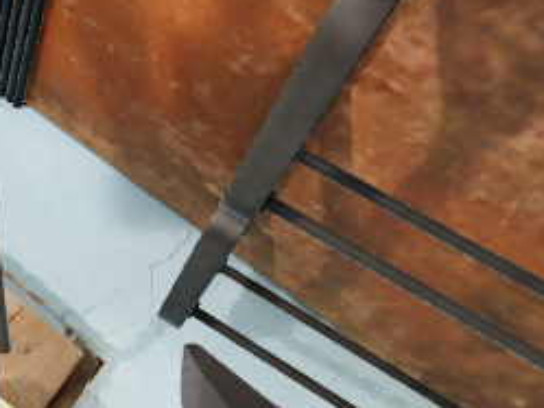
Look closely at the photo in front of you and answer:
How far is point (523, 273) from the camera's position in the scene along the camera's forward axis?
0.419m

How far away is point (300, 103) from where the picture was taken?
27.6 cm

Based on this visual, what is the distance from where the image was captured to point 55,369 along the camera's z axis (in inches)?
16.18

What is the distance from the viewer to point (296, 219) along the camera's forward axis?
36.8cm

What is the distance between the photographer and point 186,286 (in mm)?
385

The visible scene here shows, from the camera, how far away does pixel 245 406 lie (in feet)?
0.266
